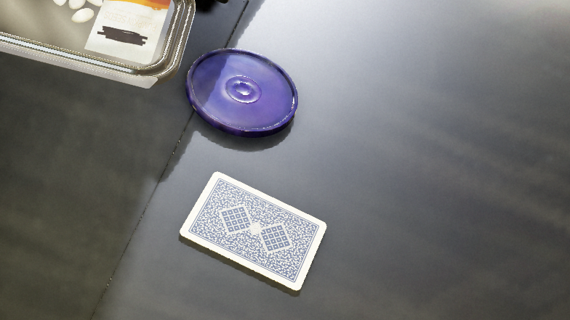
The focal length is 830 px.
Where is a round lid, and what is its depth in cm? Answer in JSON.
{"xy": [217, 96], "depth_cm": 63.4}
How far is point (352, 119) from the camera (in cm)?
66.4
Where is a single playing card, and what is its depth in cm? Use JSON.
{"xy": [243, 232], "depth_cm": 56.6}
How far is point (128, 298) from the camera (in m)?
0.515
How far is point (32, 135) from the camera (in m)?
0.575
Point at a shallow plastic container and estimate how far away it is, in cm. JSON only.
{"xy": [138, 14], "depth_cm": 67.0}
